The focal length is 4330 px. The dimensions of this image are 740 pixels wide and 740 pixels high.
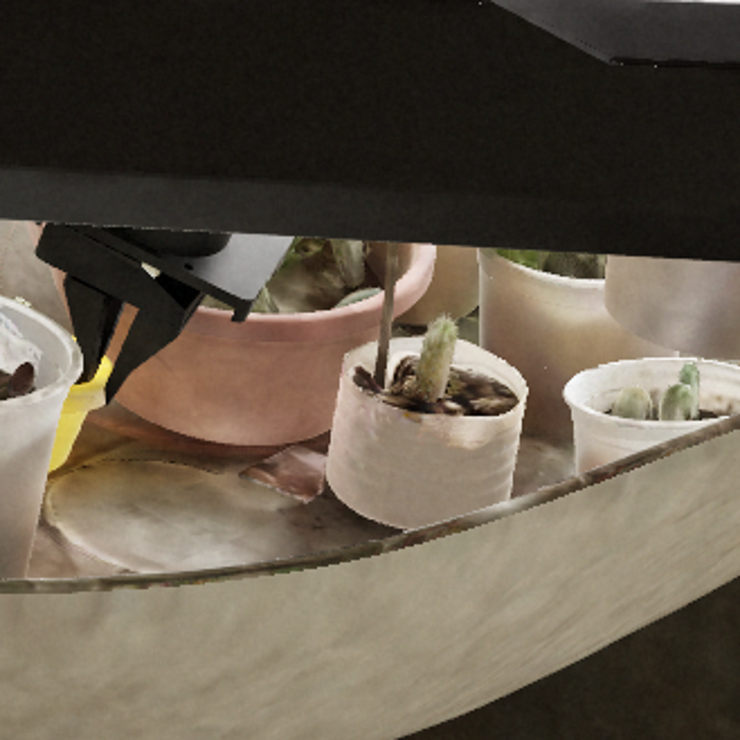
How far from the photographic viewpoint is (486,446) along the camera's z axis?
191.8 cm

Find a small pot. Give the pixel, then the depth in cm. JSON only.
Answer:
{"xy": [401, 459], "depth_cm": 191.3}

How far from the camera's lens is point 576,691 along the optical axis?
233.3cm

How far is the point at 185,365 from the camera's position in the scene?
1952mm

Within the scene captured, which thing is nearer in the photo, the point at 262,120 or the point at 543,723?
the point at 262,120

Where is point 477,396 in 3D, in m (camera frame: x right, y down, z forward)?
(0.049, 0.012, 1.952)

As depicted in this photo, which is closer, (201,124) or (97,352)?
(201,124)

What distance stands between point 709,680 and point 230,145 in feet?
2.926

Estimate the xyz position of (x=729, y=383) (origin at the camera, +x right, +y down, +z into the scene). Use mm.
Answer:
(165, 6, 1983)

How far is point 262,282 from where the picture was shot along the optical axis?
1.847 meters

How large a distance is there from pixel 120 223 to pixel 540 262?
58.6 centimetres

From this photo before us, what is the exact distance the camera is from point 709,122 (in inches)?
54.49

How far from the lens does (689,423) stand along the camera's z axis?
1906 millimetres

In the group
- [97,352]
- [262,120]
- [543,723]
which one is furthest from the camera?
[543,723]

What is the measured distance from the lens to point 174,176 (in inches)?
57.00

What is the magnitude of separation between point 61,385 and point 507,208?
39.2 centimetres

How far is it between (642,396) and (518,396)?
0.192 feet

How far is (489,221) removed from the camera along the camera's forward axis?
142.3 cm
